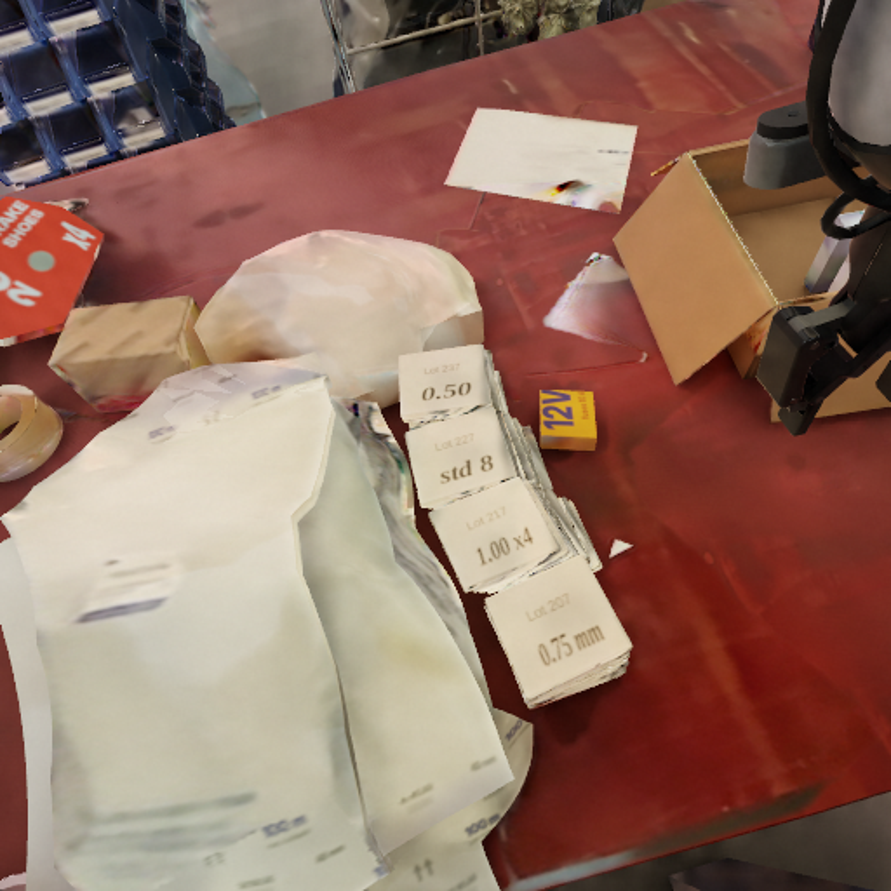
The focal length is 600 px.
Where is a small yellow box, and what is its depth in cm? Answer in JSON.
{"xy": [573, 425], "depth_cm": 64.2}
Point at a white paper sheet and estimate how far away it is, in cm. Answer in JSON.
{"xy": [590, 171], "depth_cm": 90.3}
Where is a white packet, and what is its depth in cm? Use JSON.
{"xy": [446, 388], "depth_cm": 59.5}
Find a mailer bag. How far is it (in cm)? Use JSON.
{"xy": [183, 684], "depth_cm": 40.1}
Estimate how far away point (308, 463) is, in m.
0.469
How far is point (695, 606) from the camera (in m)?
0.557
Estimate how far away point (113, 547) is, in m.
0.451
